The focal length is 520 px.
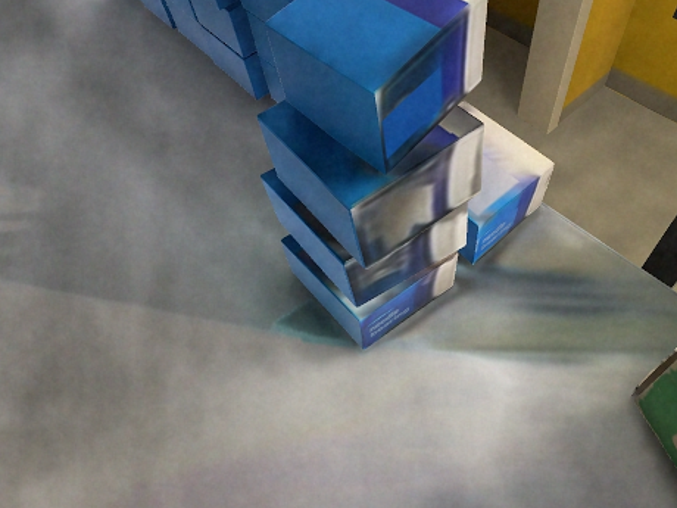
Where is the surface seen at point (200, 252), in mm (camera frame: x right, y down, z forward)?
(-57, -1, 219)

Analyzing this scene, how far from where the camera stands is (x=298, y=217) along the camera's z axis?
156mm

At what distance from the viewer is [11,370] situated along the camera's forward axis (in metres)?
0.202

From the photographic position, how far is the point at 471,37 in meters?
0.118

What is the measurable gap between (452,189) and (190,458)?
4.75 inches

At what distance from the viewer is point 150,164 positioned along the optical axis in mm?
251

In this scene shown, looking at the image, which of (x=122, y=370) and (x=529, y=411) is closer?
(x=529, y=411)

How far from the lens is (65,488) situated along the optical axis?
176mm

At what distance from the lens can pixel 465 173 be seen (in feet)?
0.448

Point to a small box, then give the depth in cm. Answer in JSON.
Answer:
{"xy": [327, 46], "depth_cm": 11.1}

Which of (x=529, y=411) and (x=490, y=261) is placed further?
(x=490, y=261)

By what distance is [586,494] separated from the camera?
0.510 ft

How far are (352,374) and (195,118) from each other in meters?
0.158

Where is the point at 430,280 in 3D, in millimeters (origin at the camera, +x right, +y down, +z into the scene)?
(31, 9, 175)

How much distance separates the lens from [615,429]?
163mm

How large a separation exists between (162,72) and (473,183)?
8.51 inches

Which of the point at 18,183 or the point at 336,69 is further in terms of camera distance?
the point at 18,183

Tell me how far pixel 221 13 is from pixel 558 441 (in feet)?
0.693
